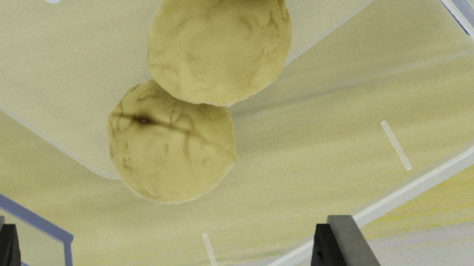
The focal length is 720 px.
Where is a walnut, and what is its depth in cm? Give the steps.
Position in the image: (207, 24)
Edges: (148, 28), (286, 57)
Apparent size = √((286 − 148)² + (57 − 28)²) = 141 px
Real size ≈ 3.7 cm
Depth = focal length × real size / apparent size = 720 × 3.7 / 141 = 18.9 cm
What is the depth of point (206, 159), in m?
0.201
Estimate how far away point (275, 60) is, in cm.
18.4
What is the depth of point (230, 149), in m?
0.206
